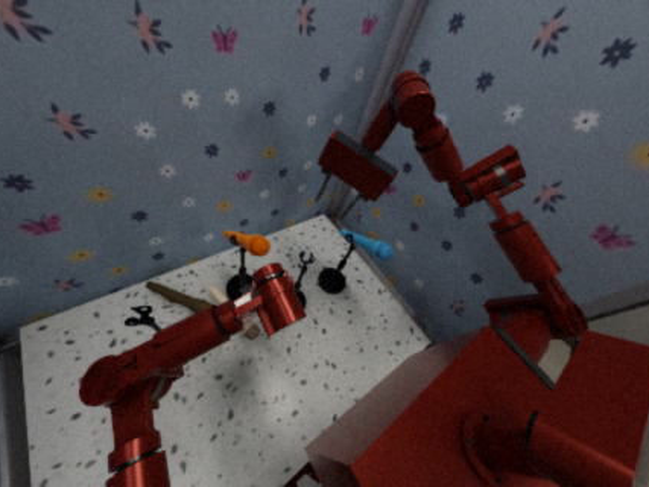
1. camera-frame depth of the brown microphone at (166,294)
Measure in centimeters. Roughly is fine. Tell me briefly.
Roughly 73 cm from the viewpoint.
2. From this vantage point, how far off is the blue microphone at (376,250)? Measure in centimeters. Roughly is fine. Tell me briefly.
66 cm from the camera.
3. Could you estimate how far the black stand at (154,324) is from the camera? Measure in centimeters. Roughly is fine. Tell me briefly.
It's about 50 cm away.
